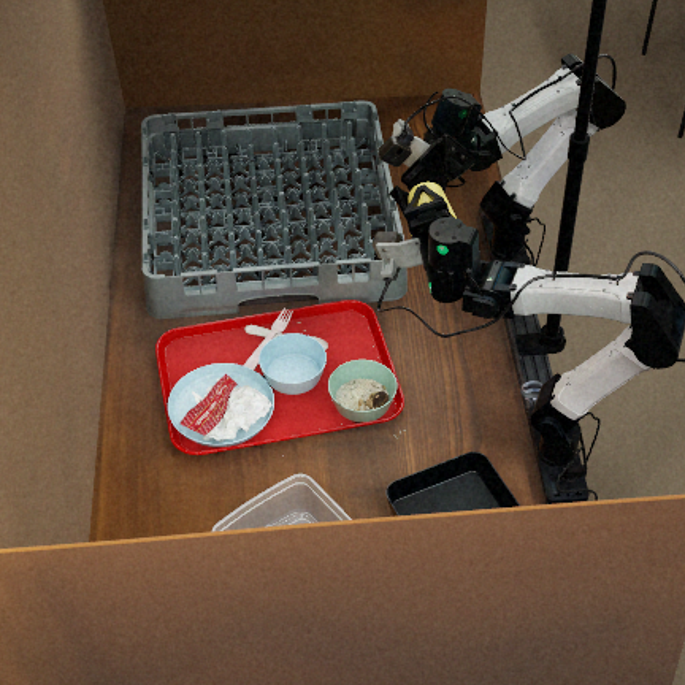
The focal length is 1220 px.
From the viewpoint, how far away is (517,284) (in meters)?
1.781

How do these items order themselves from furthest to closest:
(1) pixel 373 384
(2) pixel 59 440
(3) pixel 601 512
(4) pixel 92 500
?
(1) pixel 373 384, (4) pixel 92 500, (2) pixel 59 440, (3) pixel 601 512

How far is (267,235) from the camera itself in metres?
2.421

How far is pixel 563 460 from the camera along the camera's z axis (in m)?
2.007

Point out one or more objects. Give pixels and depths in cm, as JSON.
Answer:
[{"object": "green bowl", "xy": [344, 376], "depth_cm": 215.7}, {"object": "light blue bowl", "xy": [278, 359], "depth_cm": 221.0}, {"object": "white paper napkin", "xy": [237, 416], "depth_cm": 208.1}, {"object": "gray dishwasher rack", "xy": [360, 126], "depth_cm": 261.5}]

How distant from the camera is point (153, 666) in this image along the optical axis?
4.308ft

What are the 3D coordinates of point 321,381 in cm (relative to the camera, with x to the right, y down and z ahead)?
(-3.8, 7.0, 218.0)

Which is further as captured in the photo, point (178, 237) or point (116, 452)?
point (178, 237)

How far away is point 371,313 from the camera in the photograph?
2.276 m

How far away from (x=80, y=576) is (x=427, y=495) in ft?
3.092

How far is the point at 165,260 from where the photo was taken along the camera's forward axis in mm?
2382

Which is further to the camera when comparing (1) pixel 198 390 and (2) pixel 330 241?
(2) pixel 330 241

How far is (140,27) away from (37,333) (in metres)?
1.098

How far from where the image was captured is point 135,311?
2.307 meters

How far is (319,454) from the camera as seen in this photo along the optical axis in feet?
6.807

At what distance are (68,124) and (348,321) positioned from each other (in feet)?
2.016

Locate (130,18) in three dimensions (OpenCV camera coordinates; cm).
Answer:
(-44.5, -68.1, 257.4)

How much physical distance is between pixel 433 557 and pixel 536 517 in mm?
112
